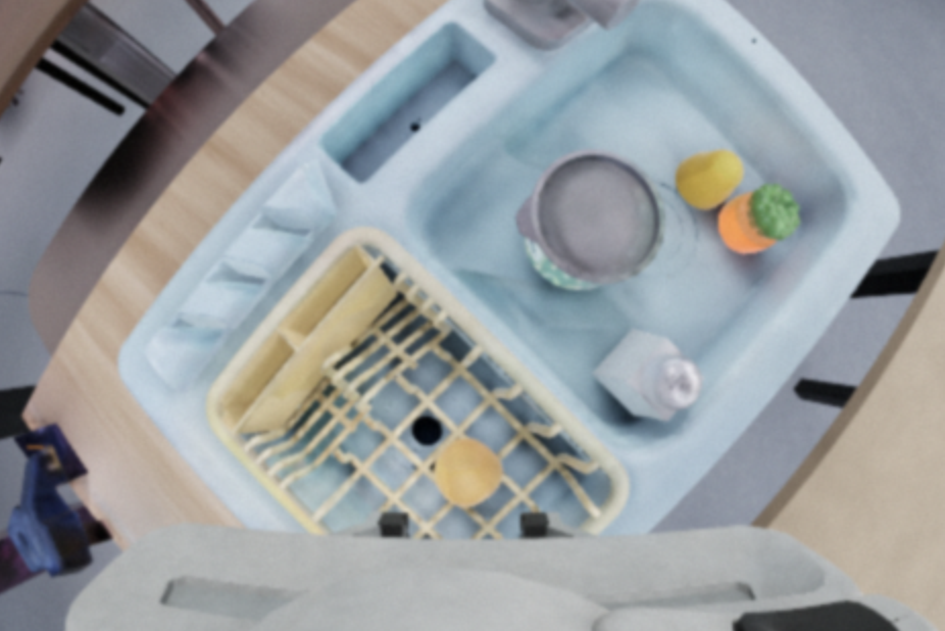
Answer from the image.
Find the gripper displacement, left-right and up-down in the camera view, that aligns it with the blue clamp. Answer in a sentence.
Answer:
Shift it 28.8 centimeters left and 5.1 centimeters down.
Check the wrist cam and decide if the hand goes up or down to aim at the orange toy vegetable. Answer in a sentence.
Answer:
It has to go up to point at the orange toy vegetable.
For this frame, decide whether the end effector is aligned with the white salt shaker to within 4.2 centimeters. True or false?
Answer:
False
